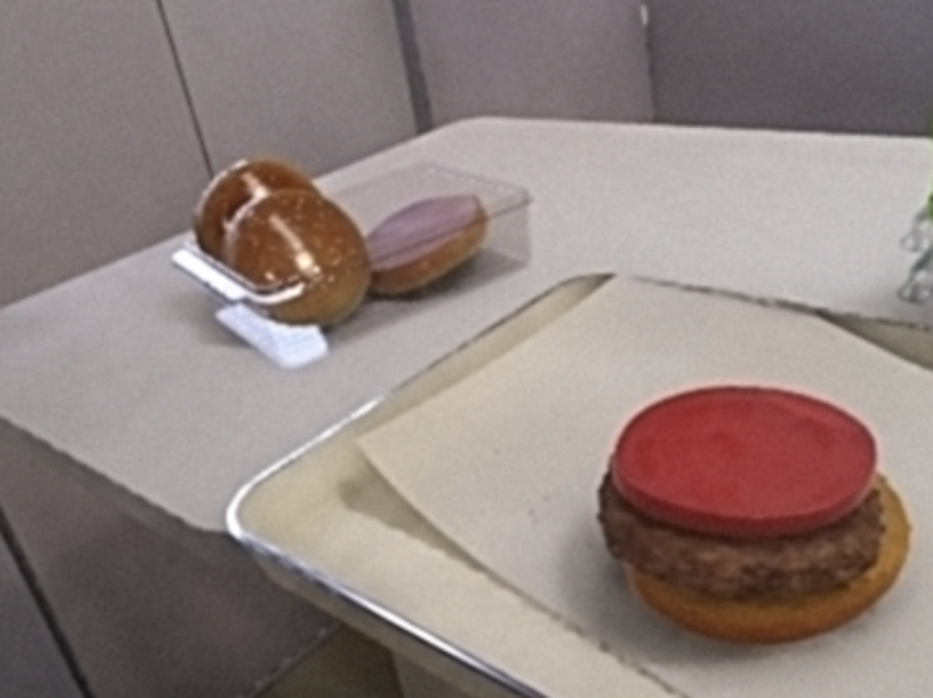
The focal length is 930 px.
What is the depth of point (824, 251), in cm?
56.2
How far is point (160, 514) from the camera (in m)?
0.429
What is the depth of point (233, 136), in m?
1.213
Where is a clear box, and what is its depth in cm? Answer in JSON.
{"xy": [459, 261], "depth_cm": 56.9}
